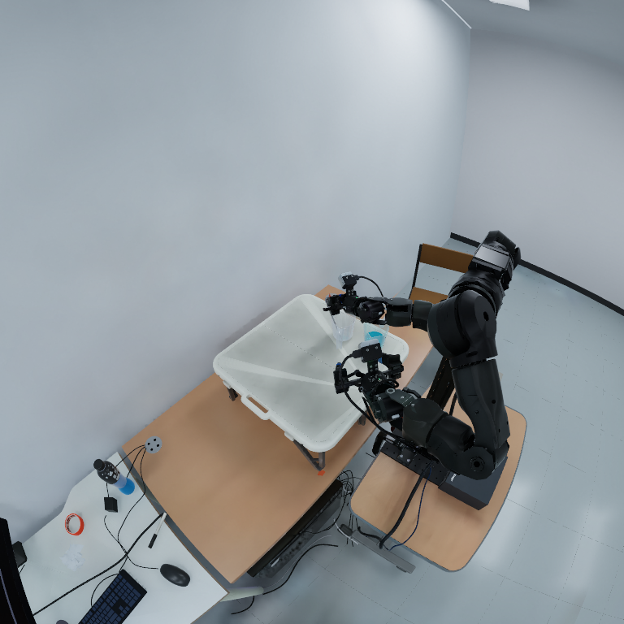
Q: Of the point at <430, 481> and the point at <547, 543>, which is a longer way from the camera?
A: point at <547, 543>
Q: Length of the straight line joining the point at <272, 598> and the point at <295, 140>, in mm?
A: 2183
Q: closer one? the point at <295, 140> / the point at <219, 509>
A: point at <219, 509>
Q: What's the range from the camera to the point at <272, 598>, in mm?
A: 1068
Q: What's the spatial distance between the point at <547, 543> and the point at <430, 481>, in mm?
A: 1294
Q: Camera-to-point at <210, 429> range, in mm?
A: 1095
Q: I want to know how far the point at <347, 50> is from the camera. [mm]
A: 1093
